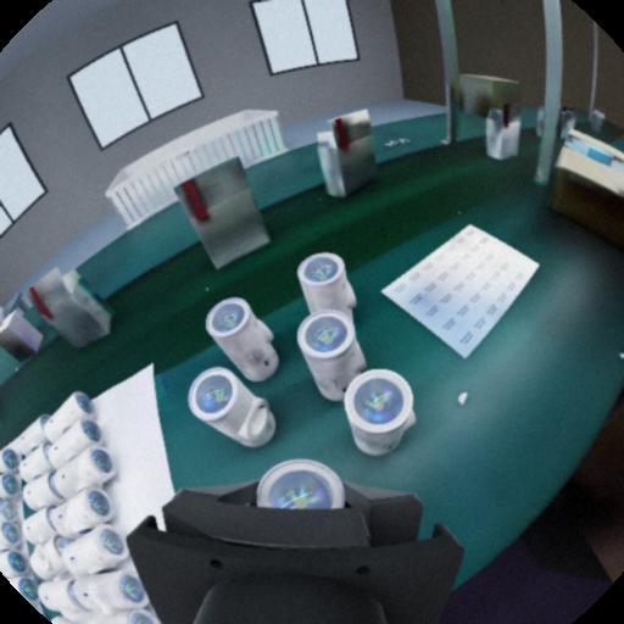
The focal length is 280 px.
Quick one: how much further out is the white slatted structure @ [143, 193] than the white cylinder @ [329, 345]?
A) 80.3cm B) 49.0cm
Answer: B
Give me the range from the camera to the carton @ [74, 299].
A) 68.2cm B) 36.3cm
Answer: B
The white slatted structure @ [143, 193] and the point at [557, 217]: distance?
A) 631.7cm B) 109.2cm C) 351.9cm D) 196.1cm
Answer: B
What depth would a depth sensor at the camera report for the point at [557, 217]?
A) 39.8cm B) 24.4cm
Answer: A
